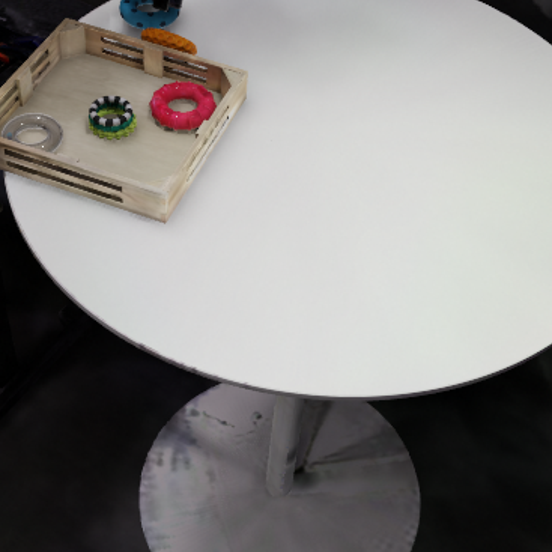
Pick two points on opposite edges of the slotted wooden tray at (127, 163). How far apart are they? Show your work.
Actual size ≈ 31.1 cm
Edges: (6, 81), (213, 149)
Size in the image = √((213 − 6)² + (149 − 81)²) = 218 px
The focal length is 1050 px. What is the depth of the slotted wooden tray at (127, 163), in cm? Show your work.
Depth = focal length × actual size / size in the image = 1050 × 31.1 / 218 = 149.8 cm
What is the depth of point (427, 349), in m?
1.272
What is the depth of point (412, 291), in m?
1.337
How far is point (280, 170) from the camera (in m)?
1.478
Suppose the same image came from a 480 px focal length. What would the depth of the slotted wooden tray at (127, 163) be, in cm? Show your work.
Depth = focal length × actual size / size in the image = 480 × 31.1 / 218 = 68.5 cm
